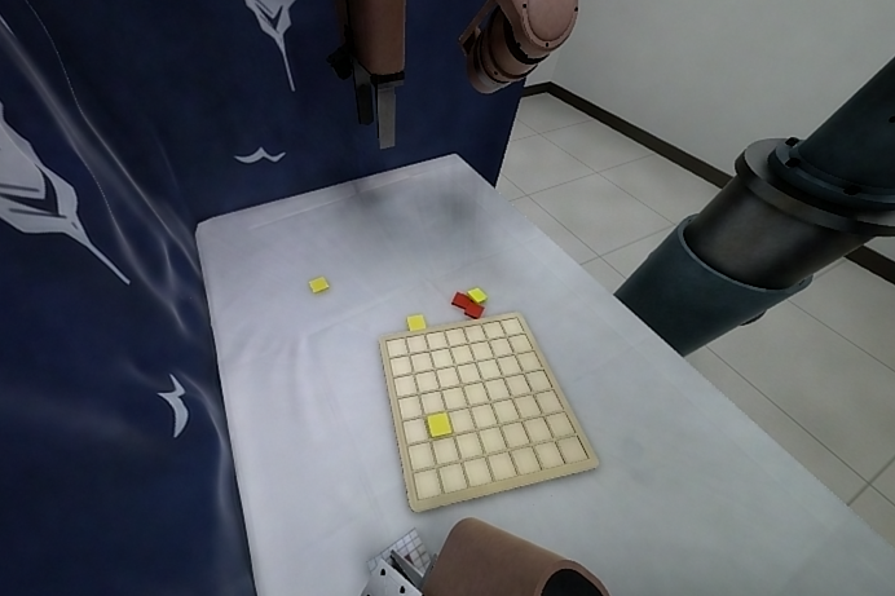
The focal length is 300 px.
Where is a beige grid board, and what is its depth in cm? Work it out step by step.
Pixel: (455, 367)
Edge pixels: (463, 322), (505, 489)
Apparent size = sqrt((505 - 463)^2 + (489 - 322)^2) = 172 px
Actual size: about 22.2 cm
Depth = focal length * actual size / apparent size = 300 * 22.2 / 172 = 38.7 cm
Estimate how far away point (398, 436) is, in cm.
35.8
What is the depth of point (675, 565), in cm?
29.9
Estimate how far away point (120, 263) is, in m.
0.268
